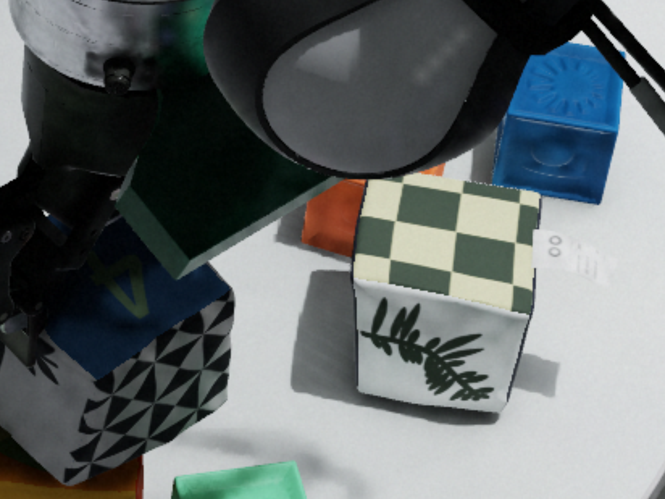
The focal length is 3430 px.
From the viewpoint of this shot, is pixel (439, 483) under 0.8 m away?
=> no
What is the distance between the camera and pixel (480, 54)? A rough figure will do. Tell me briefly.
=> 1.1 m from the camera.
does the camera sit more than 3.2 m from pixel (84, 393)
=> no
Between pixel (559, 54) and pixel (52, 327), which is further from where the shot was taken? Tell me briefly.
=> Probably pixel (559, 54).
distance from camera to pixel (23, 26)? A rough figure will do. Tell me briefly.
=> Approximately 1.2 m.
